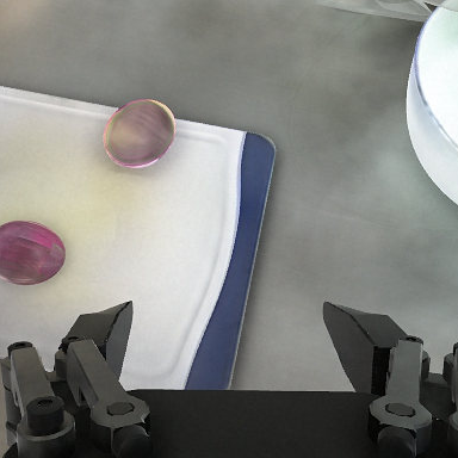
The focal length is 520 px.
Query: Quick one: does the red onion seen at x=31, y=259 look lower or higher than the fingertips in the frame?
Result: In the frame, the red onion seen at x=31, y=259 appears higher than the fingertips.
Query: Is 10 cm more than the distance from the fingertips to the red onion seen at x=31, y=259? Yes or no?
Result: no
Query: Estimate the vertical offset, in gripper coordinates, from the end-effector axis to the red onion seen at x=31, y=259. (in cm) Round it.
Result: It's 1 cm down.
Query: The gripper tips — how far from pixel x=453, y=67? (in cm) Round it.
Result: It's 31 cm.
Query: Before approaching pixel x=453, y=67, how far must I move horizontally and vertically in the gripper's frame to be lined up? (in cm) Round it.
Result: Move 19 cm right and 12 cm up.
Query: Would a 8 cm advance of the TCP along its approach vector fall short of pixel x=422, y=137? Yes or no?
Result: yes
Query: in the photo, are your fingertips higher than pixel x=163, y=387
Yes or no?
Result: Yes.
